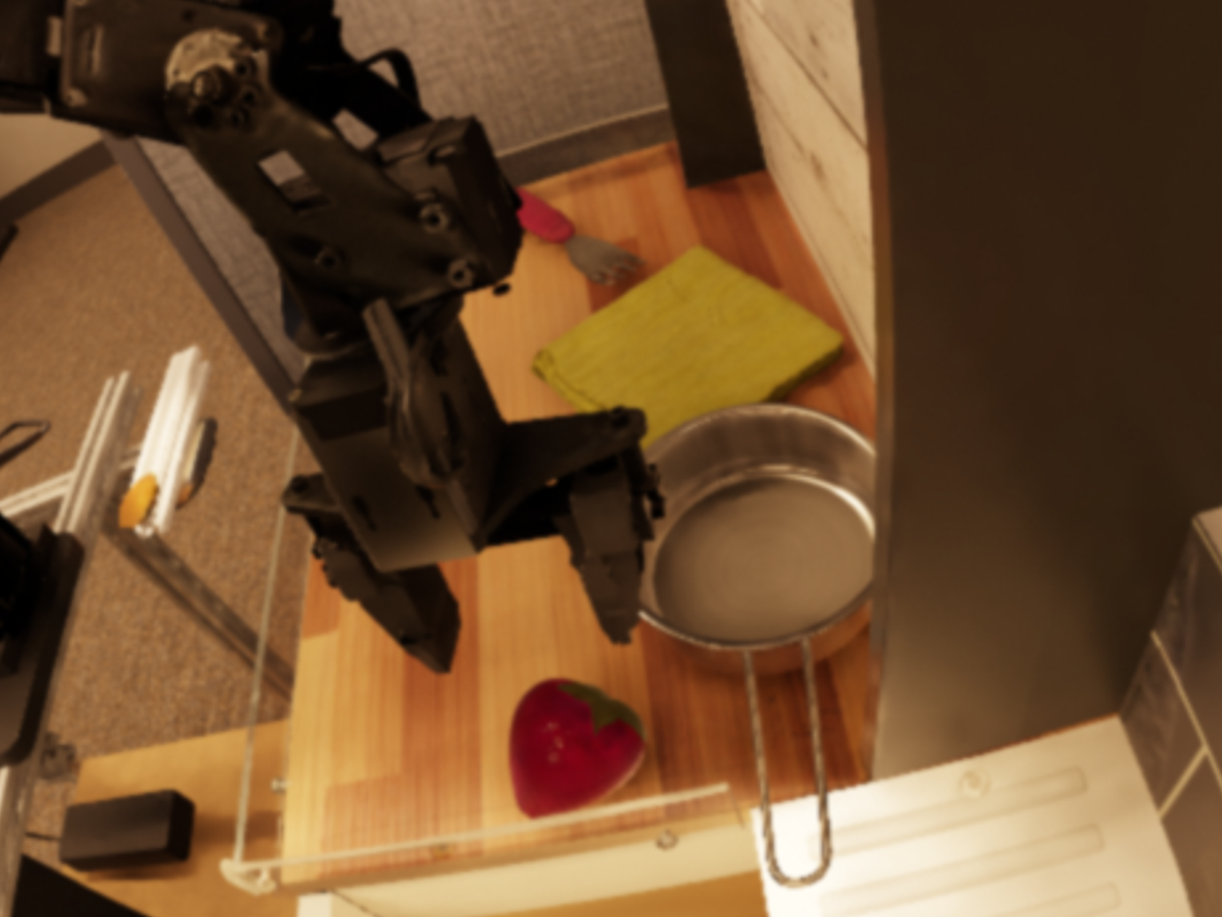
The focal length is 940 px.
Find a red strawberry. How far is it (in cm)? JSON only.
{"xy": [557, 772], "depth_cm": 26.4}
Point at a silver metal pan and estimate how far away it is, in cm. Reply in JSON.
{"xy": [751, 494], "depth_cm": 33.3}
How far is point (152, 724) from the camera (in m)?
1.122
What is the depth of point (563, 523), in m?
0.229
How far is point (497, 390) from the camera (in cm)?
41.9
